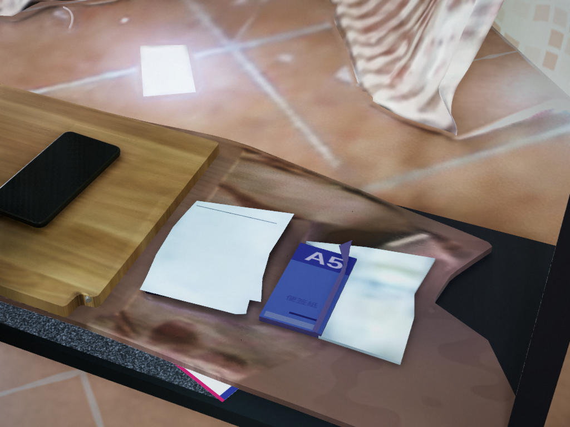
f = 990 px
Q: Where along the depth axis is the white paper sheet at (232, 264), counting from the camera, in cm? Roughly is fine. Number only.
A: 108
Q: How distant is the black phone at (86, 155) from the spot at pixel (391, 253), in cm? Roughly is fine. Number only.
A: 39
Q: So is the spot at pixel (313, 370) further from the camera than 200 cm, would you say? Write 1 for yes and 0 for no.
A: 0
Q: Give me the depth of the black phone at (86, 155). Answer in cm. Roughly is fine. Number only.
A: 120
